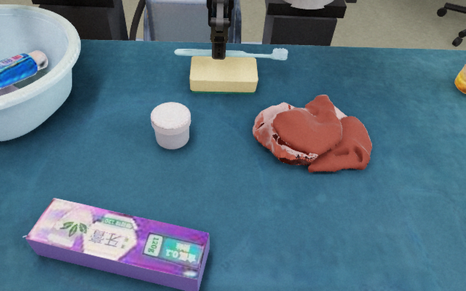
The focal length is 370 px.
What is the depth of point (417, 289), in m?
0.420
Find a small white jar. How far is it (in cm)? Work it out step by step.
Location: (182, 140)
Endpoints: (156, 140), (189, 137)
Apparent size = √((189 − 156)² + (140 − 137)²) = 33 px
True size ≈ 4.6 cm
Distance from the camera = focal length × true size ÷ apparent size = 370 × 4.6 ÷ 33 = 51.6 cm
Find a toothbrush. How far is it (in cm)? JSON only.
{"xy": [279, 52], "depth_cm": 60.8}
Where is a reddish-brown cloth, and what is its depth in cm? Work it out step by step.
Location: (319, 135)
Endpoints: (253, 135), (367, 131)
Apparent size = √((367 − 253)² + (135 − 131)²) = 114 px
True size ≈ 17.6 cm
Distance from the camera = focal length × true size ÷ apparent size = 370 × 17.6 ÷ 114 = 57.1 cm
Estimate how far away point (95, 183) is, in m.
0.491
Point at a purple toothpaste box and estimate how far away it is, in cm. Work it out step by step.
Location: (180, 252)
Endpoints: (36, 223), (205, 263)
Apparent size = √((205 − 36)² + (263 − 223)²) = 174 px
True size ≈ 18.8 cm
Distance from the camera = focal length × true size ÷ apparent size = 370 × 18.8 ÷ 174 = 40.0 cm
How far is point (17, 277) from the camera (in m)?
0.403
